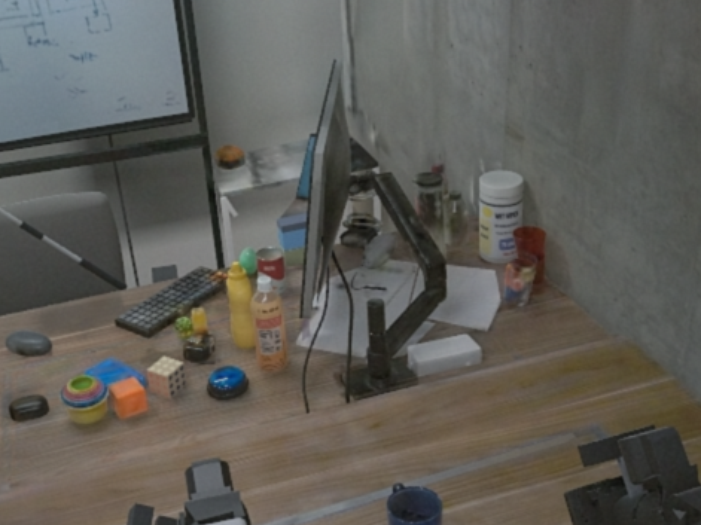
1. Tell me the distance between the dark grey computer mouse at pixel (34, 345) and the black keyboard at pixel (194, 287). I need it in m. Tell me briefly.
Straight line: 0.40 metres.
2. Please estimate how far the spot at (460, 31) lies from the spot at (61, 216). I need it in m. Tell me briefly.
Somewhere around 1.22 metres.
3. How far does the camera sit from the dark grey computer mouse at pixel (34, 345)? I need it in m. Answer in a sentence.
The depth is 2.08 metres.
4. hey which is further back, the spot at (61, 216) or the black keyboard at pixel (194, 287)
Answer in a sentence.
The farther one is the spot at (61, 216).
